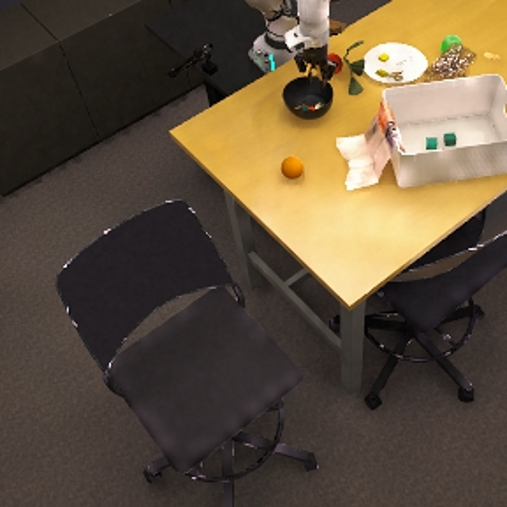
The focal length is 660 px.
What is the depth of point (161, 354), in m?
2.063
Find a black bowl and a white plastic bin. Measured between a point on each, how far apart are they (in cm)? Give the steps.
Black bowl: at (310, 92), depth ≈ 228.9 cm
White plastic bin: at (481, 122), depth ≈ 216.4 cm
Gap in the image plane ≈ 57.1 cm
Depth gap = 228.9 - 216.4 = 12.5 cm
Total distance = √(gap in the image plane² + depth gap²) = √(57.1² + 12.5²) = 58.5 cm
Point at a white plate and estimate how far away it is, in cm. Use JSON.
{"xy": [418, 60], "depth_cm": 234.7}
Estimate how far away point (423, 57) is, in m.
2.349
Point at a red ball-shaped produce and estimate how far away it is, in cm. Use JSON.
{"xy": [331, 57], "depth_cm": 229.1}
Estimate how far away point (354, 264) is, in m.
1.880
